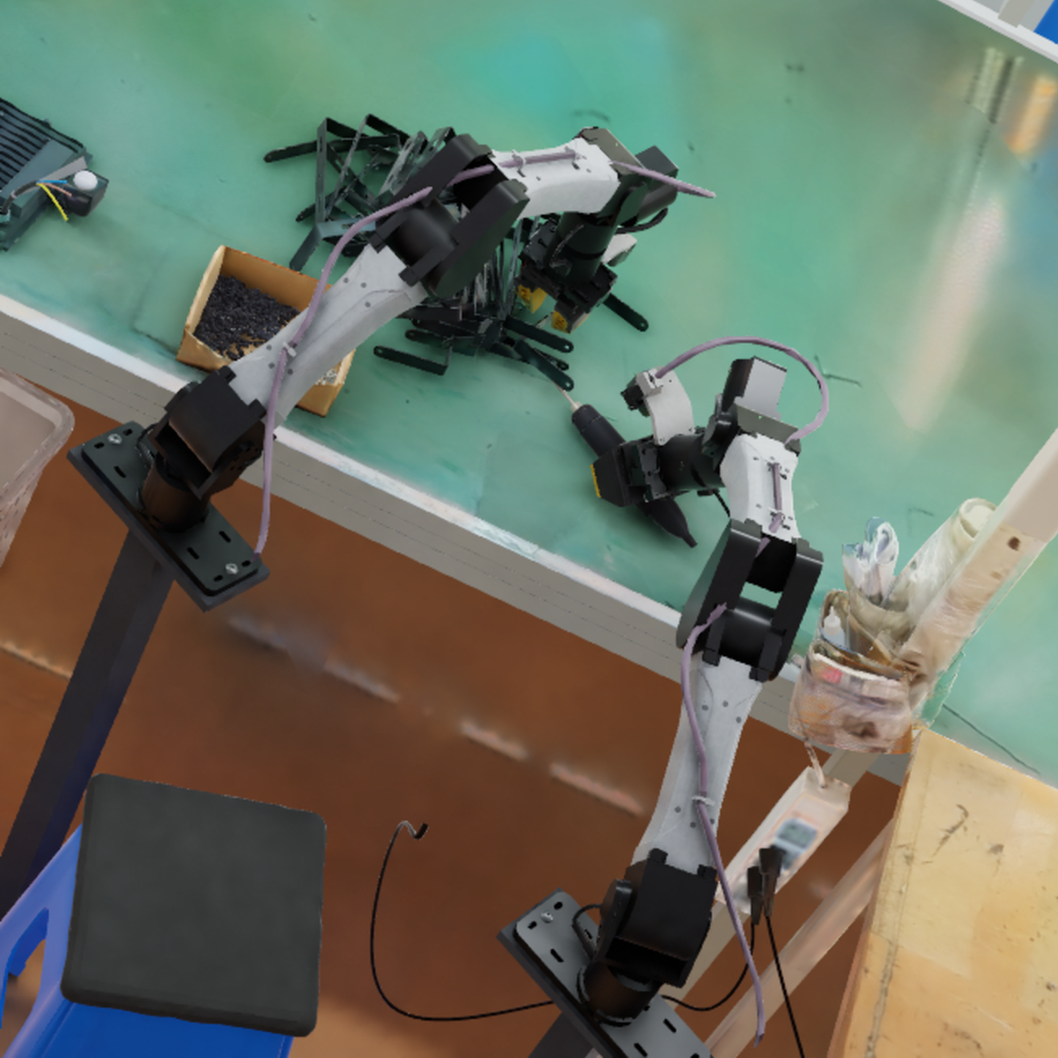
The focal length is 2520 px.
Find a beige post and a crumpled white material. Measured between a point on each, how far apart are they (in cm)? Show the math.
Beige post: at (932, 636), depth ~ 240.9 cm
Crumpled white material: at (873, 571), depth ~ 244.2 cm
Gap across the image ~ 8.0 cm
Depth gap = 244.2 - 240.9 = 3.3 cm
Straight-line distance = sqrt(gap across the image**2 + depth gap**2) = sqrt(8.0**2 + 3.3**2) = 8.7 cm
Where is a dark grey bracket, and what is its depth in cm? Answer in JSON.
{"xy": [533, 335], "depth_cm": 268.0}
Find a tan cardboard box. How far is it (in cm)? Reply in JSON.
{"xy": [277, 283], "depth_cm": 260.7}
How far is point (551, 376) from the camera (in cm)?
267.4
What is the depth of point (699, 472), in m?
2.515
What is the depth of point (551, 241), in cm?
261.3
